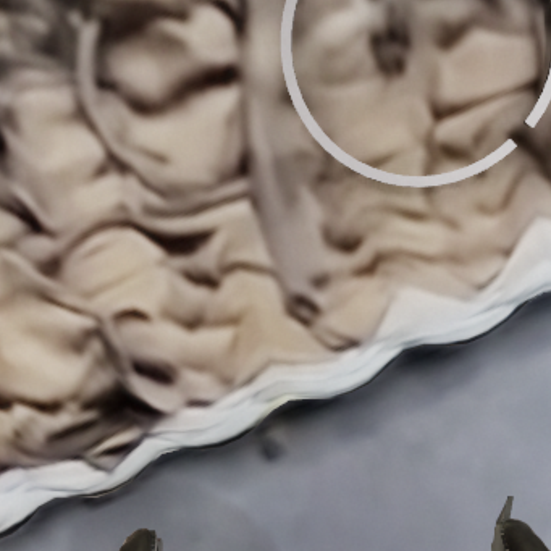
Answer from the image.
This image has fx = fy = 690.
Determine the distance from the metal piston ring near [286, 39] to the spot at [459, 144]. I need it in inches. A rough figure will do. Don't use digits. Two inches.
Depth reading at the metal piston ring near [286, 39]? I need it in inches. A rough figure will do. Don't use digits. Six inches.
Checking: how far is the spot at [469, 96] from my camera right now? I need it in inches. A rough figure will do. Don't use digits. Six inches.
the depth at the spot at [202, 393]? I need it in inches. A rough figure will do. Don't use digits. Seven inches.
